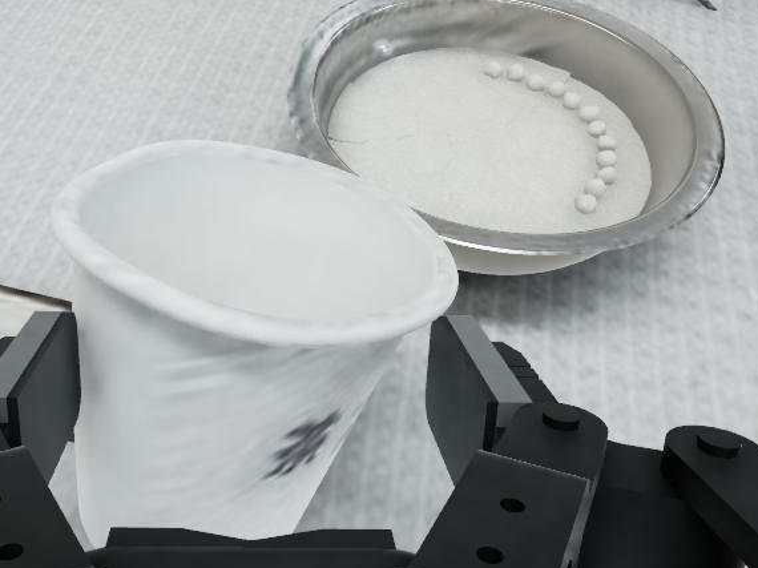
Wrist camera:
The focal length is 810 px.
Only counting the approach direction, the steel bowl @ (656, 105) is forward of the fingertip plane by 135 mm.
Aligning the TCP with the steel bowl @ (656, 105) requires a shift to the right.
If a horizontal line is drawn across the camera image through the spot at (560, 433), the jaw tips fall above it.
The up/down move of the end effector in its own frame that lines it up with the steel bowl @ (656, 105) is 31 mm up.
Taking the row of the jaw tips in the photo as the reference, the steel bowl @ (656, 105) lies above it.
